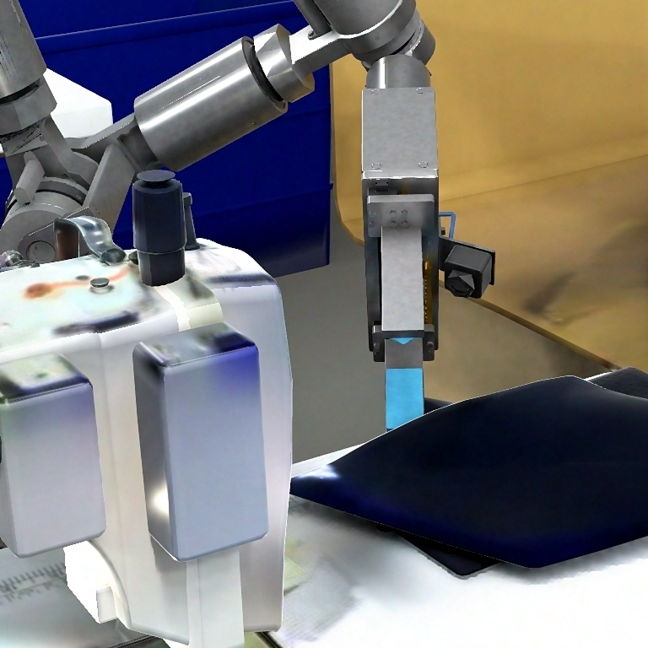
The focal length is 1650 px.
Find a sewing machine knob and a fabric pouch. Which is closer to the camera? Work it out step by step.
Sewing machine knob: at (150, 191), depth: about 59.3 cm
Fabric pouch: at (486, 488), depth: about 87.7 cm
Comparison: 59.3 < 87.7
Closer: sewing machine knob
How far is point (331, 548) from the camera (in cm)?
86.0
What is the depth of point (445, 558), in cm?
83.7
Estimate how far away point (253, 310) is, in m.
0.62
